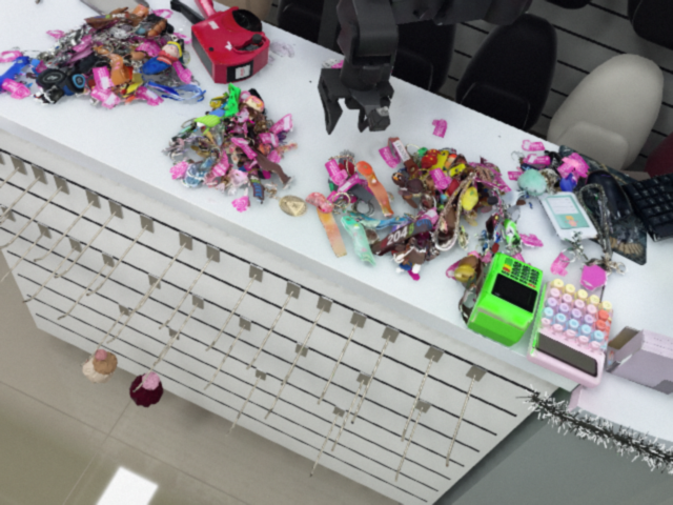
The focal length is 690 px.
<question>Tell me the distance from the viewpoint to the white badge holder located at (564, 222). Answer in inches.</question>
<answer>About 46.6 inches</answer>
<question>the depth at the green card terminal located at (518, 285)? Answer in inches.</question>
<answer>About 42.2 inches</answer>
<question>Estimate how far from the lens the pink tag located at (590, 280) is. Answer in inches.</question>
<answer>About 45.0 inches</answer>
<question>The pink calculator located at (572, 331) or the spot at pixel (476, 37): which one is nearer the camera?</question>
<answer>The pink calculator located at (572, 331)</answer>
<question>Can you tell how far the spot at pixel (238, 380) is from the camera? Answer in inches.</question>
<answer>About 66.1 inches</answer>
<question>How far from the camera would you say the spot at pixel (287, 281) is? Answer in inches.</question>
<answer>About 48.0 inches</answer>
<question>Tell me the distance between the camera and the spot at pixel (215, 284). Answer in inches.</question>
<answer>About 53.1 inches</answer>
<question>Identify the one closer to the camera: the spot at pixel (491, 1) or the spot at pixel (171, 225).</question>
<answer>The spot at pixel (491, 1)</answer>
